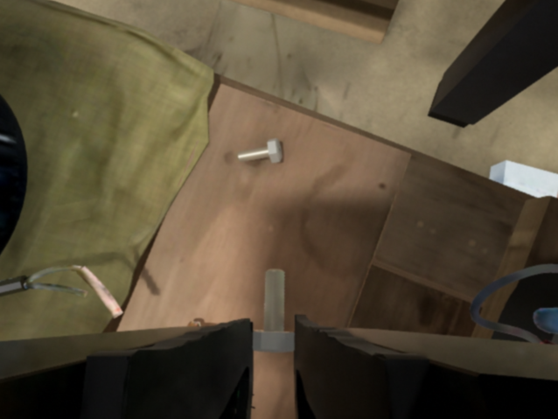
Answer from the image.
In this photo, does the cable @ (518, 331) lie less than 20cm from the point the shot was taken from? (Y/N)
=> Y
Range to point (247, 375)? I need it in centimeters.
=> 6.7cm
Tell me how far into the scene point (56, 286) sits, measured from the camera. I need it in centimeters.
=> 11.7cm
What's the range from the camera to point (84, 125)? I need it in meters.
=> 0.154m
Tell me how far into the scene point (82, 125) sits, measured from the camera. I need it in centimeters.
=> 15.4cm
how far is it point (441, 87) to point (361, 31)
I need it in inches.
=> 5.2in
